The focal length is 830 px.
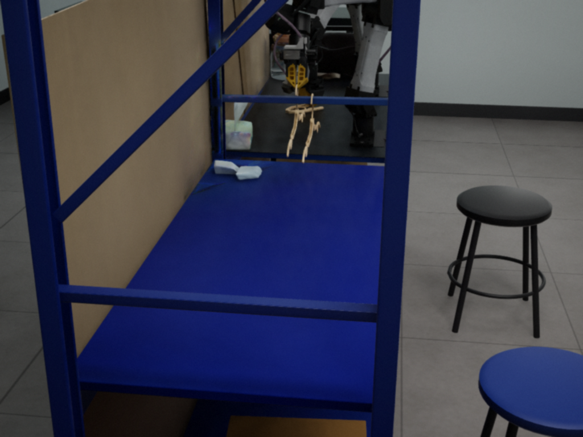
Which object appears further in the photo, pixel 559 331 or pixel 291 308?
pixel 559 331

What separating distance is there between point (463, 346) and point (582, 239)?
1162mm

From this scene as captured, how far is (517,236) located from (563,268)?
1.109ft

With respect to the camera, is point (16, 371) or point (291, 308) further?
point (16, 371)

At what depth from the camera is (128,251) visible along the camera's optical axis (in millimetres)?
1634

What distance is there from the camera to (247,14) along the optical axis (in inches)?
85.77

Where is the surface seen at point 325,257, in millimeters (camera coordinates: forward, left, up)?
(1715, -71, -81)

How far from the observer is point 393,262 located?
1.089m

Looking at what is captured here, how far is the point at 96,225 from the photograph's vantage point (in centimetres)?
144.5

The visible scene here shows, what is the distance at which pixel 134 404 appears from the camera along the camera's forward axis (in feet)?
5.656

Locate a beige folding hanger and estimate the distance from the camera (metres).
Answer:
[316,127], 2.368 metres

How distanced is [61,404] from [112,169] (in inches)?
15.24

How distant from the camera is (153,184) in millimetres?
1783

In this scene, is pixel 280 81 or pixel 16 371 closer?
pixel 16 371

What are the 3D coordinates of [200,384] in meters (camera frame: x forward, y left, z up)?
(1.277, 0.140, -0.257)

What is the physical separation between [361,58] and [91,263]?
49.32 inches

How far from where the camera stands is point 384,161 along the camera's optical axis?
2340 mm

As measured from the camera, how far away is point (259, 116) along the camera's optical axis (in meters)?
2.731
